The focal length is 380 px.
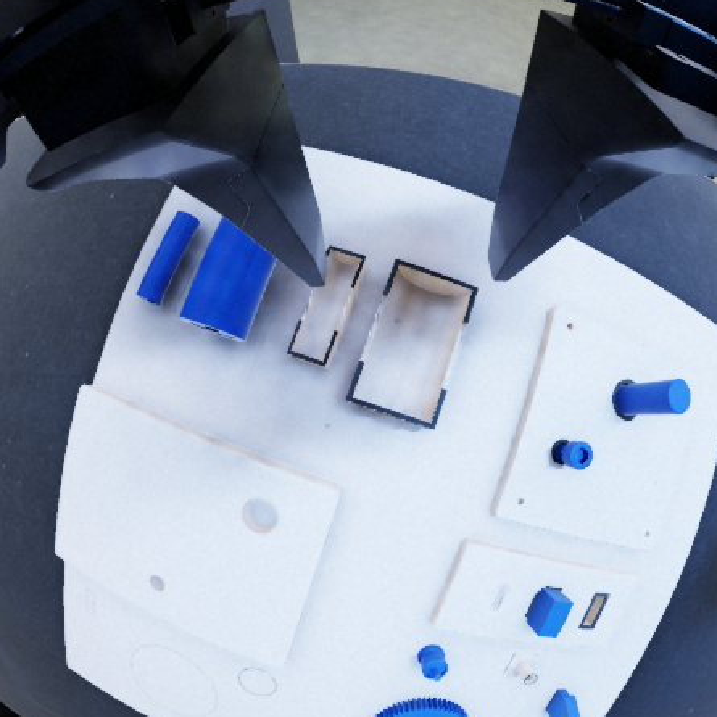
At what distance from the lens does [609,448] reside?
0.527ft

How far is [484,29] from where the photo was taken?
1.128 metres

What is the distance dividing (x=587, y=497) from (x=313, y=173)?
0.224 metres

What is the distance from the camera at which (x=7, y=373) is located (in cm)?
19.1

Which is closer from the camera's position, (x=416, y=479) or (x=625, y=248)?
(x=416, y=479)

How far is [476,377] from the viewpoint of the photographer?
17.6cm

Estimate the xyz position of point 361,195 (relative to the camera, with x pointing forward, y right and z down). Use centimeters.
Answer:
(19.1, 0.1, -8.7)

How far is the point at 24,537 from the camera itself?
174 millimetres

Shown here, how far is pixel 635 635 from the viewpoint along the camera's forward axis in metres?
0.150

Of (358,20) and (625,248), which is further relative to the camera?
(358,20)

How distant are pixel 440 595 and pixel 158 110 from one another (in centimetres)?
20.4

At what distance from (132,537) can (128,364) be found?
9.0 cm

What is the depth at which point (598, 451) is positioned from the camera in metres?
0.161

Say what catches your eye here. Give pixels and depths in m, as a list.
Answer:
- blue block [550, 608]: 0.136 m
- blue upright cylinder [634, 398]: 0.149 m
- thin blue rod [171, 247]: 0.176 m

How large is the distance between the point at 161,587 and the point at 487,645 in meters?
0.178

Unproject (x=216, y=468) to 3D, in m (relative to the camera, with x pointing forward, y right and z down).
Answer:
(0.160, -0.065, 0.048)

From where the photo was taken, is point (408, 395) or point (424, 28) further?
point (424, 28)

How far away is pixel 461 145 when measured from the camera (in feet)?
0.665
